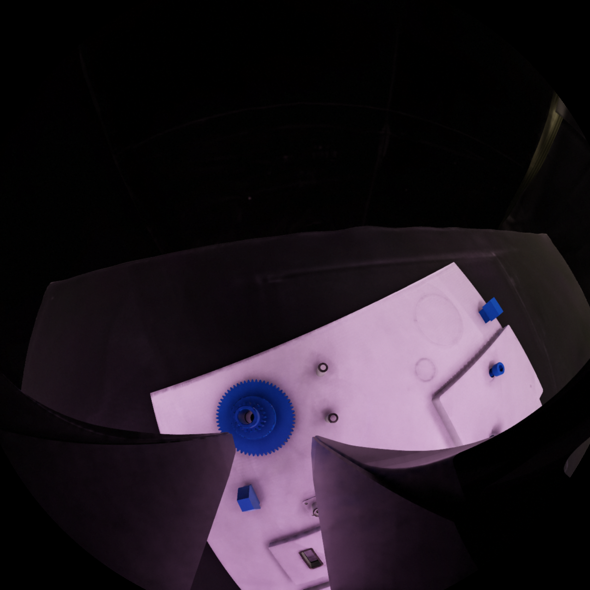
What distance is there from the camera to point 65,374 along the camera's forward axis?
16.9 centimetres

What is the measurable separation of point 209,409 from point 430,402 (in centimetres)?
19.4

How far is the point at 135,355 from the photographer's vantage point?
0.630 ft

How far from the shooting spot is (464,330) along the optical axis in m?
0.20

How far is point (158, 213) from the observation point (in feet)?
1.84

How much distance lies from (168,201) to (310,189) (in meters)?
0.45

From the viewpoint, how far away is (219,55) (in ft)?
0.93

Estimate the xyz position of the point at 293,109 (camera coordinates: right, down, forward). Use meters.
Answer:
(-0.004, -0.479, 0.450)

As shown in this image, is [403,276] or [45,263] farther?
[45,263]

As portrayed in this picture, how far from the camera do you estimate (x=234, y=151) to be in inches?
19.58

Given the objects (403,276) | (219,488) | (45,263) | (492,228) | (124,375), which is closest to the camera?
(219,488)

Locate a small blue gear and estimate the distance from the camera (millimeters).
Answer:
(256, 412), 129 millimeters

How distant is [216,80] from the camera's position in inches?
13.12

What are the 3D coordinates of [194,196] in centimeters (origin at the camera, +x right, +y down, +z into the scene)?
(-28.7, -28.1, 56.5)

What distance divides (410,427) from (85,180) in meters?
0.88

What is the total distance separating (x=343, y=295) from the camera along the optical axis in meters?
0.23

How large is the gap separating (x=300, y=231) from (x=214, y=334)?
696 mm

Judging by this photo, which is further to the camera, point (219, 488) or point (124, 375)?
point (124, 375)
